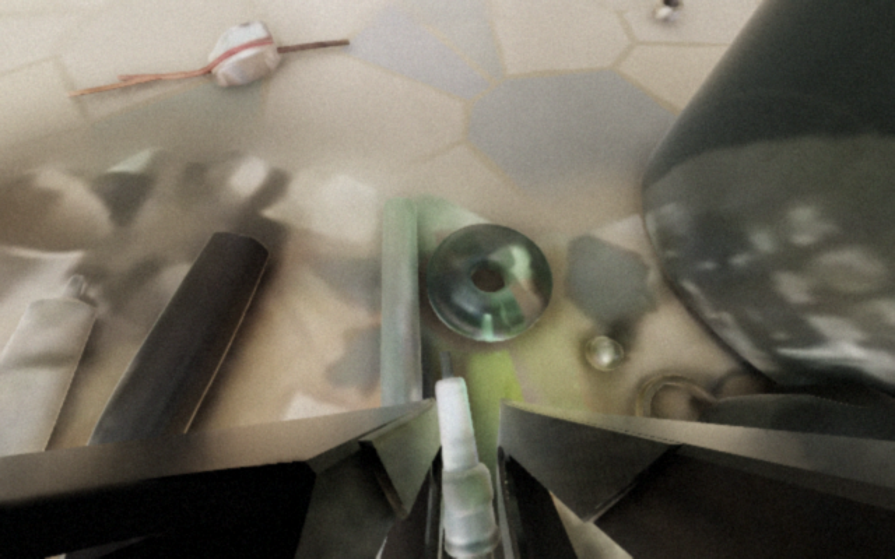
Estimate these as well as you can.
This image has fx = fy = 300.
From this photo, how wide is the dark round disc at pixel (508, 243) in inches? Just the number.
=> 1.8
What depth does the camera see the acorn nut at pixel (613, 357) at in inches? Just the number.
=> 3.8
